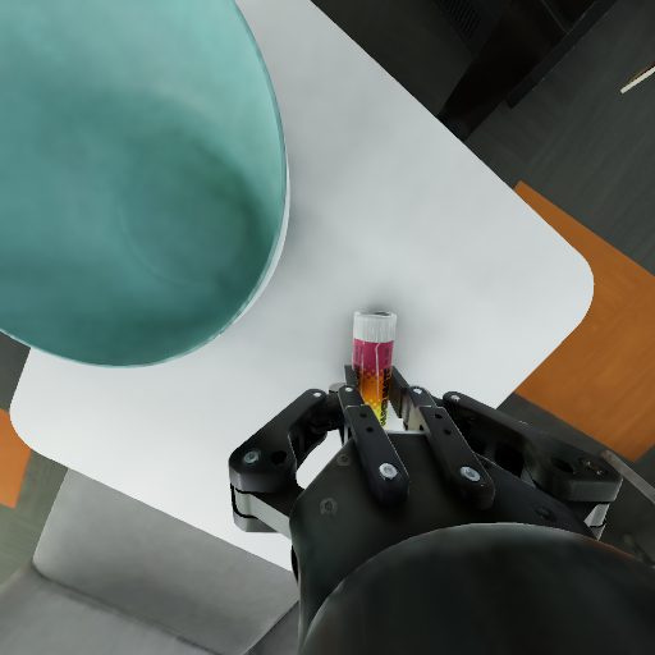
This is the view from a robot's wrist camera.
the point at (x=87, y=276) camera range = 13.5 centimetres
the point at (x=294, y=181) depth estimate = 14.1 centimetres
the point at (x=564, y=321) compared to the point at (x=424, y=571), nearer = The point at (x=424, y=571)
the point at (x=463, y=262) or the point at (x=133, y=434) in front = The point at (x=463, y=262)
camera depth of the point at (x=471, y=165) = 13.7 centimetres
